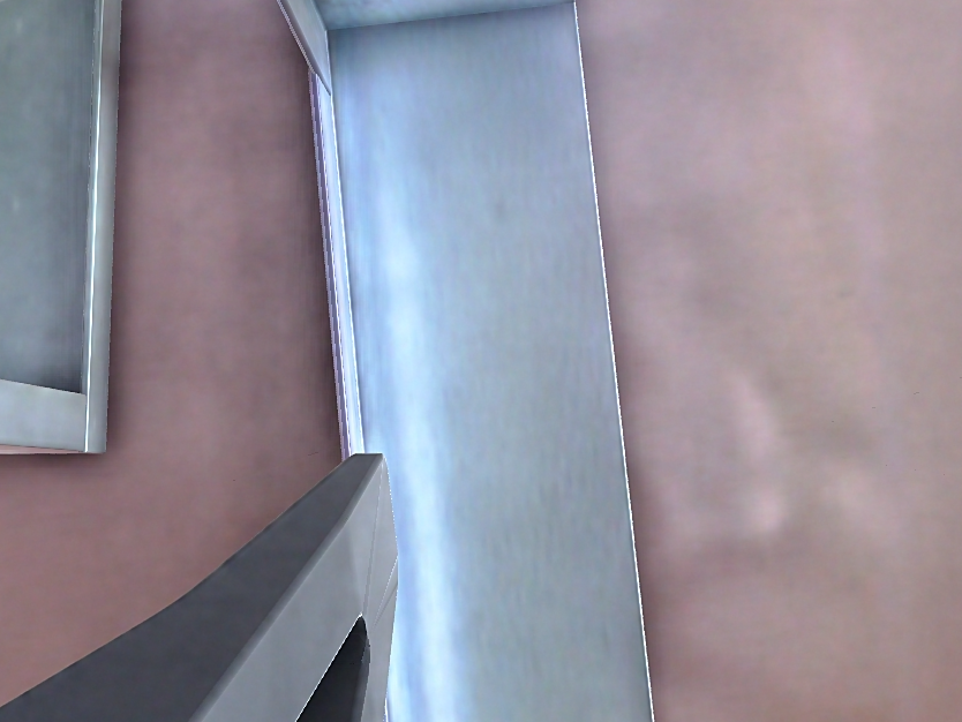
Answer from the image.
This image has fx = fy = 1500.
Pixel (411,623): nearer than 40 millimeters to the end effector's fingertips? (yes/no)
No

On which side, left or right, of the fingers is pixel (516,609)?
Should be left.

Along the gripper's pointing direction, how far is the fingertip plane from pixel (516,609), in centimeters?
4.1 centimeters along the approach axis.

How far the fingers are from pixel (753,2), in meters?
approx 0.096 meters

